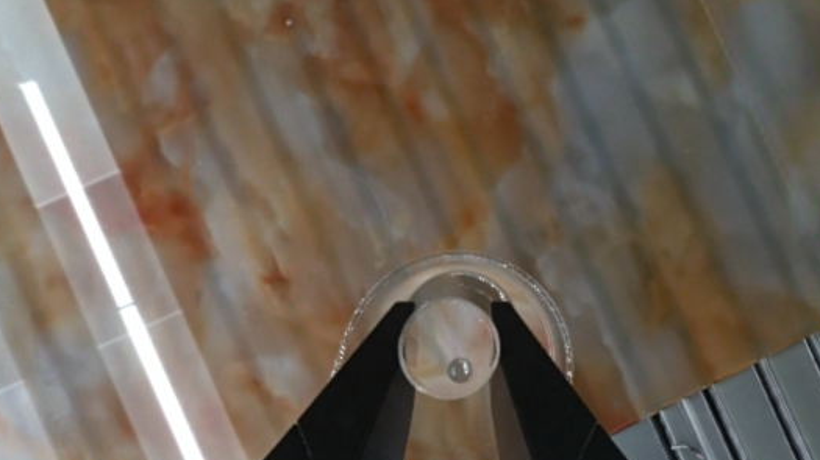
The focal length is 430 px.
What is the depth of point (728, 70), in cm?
29.4
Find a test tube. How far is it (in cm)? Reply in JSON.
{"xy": [459, 367], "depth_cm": 23.7}
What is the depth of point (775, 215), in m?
0.294
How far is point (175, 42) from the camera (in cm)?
29.4
